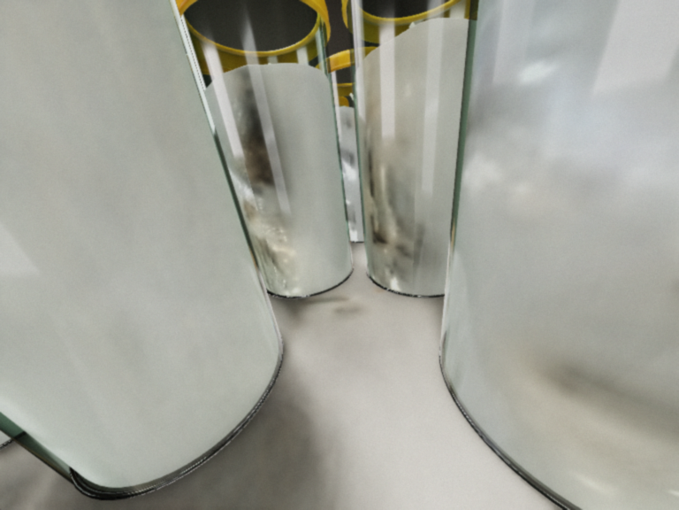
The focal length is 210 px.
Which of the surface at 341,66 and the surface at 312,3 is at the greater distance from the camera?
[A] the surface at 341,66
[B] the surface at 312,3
A
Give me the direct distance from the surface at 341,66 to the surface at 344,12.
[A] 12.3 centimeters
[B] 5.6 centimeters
B
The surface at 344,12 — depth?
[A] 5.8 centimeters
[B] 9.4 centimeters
B
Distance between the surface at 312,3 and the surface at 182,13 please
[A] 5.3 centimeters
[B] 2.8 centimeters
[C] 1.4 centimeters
A
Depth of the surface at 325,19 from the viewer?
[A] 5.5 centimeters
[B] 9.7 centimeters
B
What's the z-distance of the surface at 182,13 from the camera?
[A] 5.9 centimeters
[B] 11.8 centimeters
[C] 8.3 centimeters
C
